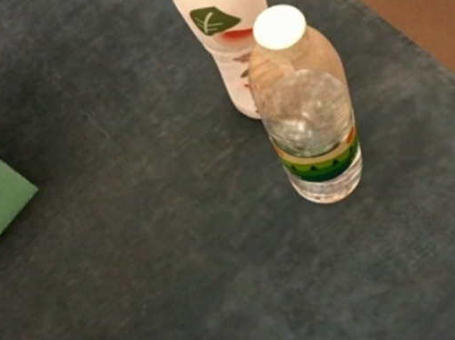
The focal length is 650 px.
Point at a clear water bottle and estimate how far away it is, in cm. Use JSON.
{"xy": [289, 103], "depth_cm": 39.6}
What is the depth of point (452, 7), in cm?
150.5
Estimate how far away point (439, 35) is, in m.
1.48
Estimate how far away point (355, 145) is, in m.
0.50
